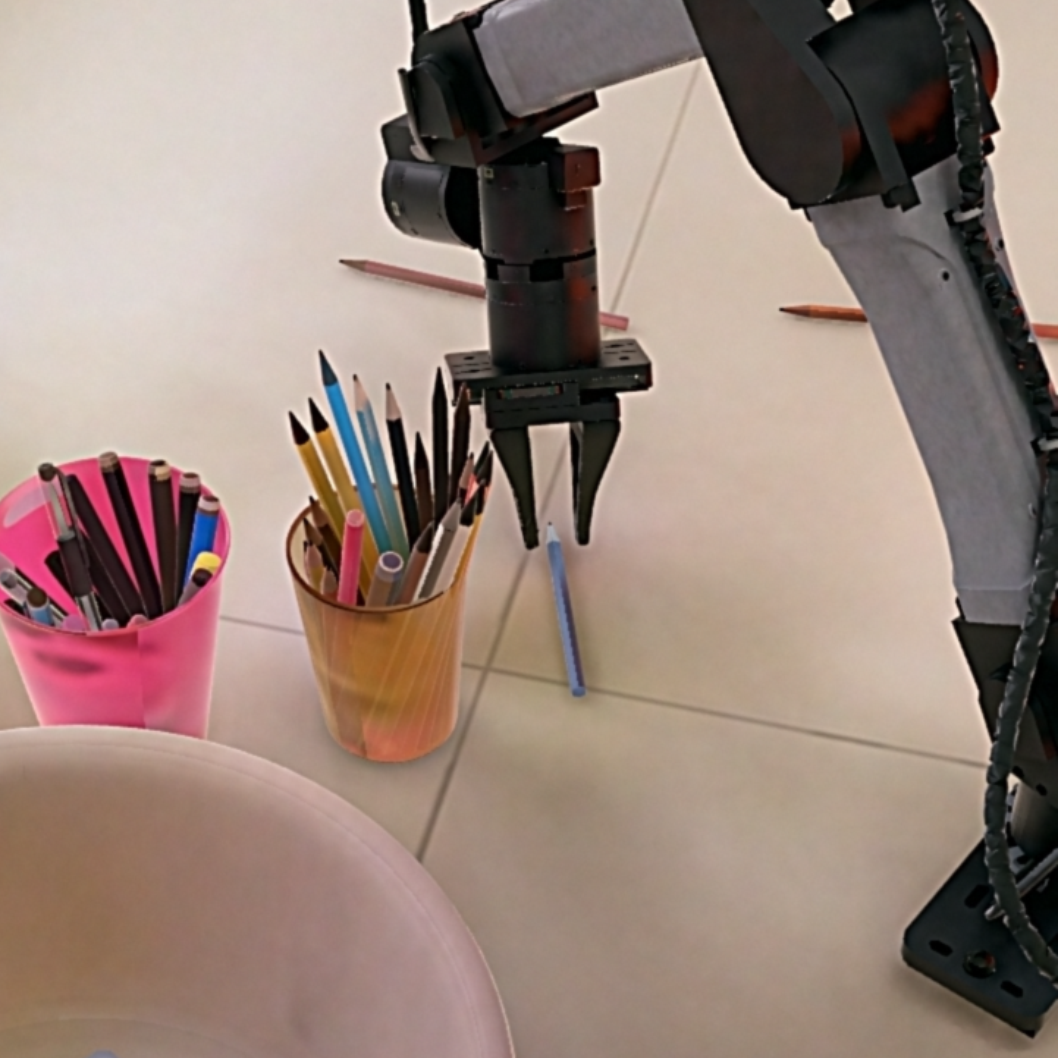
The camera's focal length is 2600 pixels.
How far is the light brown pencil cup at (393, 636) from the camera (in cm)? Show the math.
Physical span ~ 7.5 cm
Endpoints: (303, 631), (461, 641)
Span in pixels = sqrt((461 - 303)**2 + (641 - 631)**2) = 158 px
Distance = focal length * physical span / span in pixels = 2600 * 7.5 / 158 = 123.4 cm
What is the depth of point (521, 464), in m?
1.314
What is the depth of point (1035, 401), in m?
1.066
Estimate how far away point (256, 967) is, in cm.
111.0
